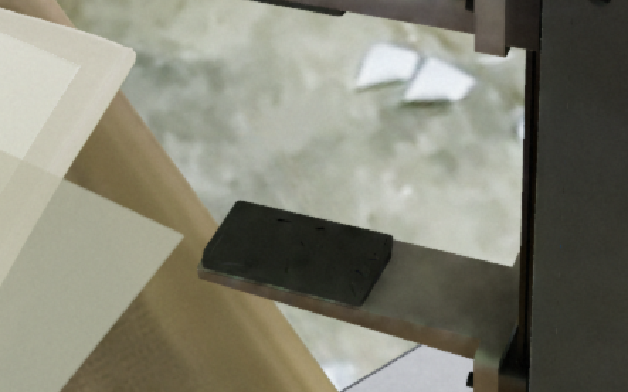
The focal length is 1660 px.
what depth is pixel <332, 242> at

422 millimetres

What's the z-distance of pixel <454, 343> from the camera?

403 millimetres

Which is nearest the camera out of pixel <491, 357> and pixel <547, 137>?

pixel <547, 137>

